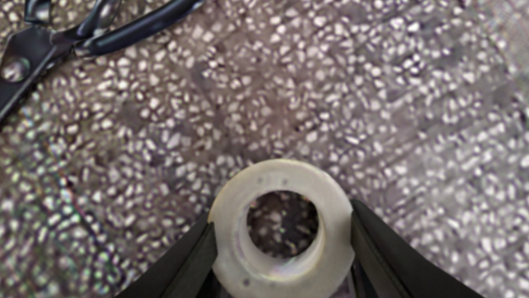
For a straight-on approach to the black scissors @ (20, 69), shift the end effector 8.6 centimetres to the left and 4.2 centimetres up.
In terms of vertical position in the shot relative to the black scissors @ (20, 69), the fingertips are further down.
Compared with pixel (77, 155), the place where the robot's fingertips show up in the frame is lower.
